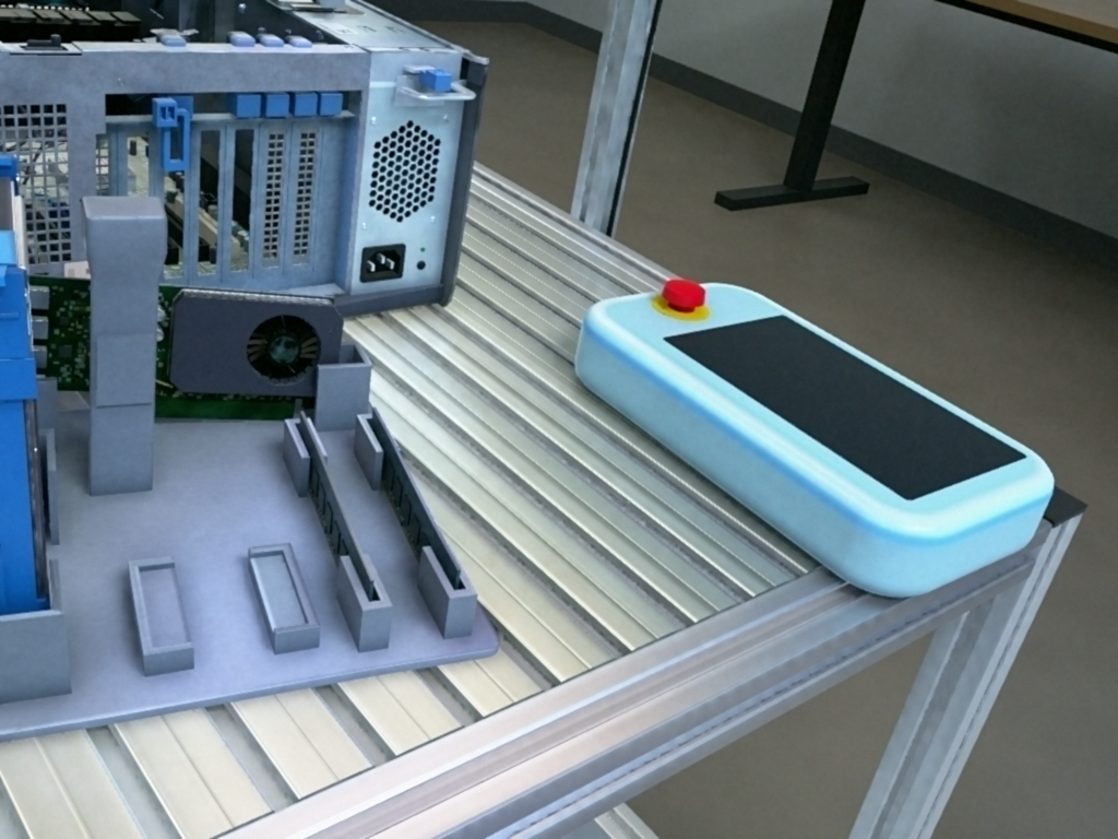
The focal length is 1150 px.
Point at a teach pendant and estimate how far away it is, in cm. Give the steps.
Pixel: (804, 442)
Edges: (586, 313), (1008, 555)
Size in the image = sqrt((1008 - 586)**2 + (555 - 313)**2) = 486 px
Physical size ~ 27.0 cm
Depth = focal length * physical size / size in the image = 1150 * 27.0 / 486 = 63.9 cm
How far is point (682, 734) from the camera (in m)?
0.50
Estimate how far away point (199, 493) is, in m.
0.54
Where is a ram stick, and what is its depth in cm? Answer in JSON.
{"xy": [330, 498], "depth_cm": 51.0}
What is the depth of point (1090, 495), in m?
2.12
